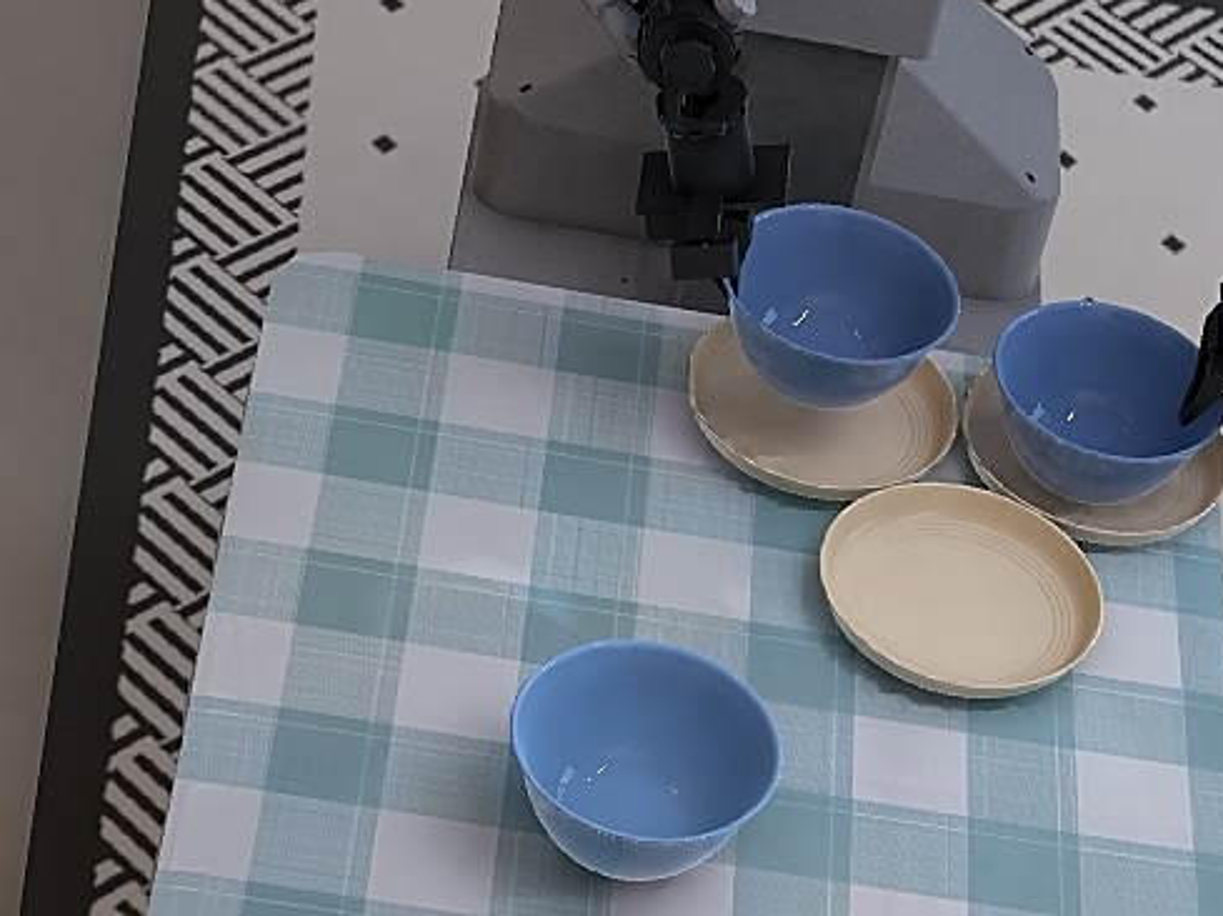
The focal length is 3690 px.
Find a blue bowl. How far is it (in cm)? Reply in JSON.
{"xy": [811, 304], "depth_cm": 264.7}
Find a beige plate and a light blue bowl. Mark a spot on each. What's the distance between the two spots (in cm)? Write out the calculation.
Beige plate: at (946, 596), depth ≈ 254.2 cm
Light blue bowl: at (666, 767), depth ≈ 235.7 cm
Gap across the image ≈ 21.2 cm
Depth gap = 254.2 - 235.7 = 18.5 cm
Straight-line distance = √(gap across the image² + depth gap²) = √(21.2² + 18.5²) = 28.1 cm
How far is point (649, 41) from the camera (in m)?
2.409
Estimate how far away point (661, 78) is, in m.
2.428
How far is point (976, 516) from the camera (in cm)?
260.0
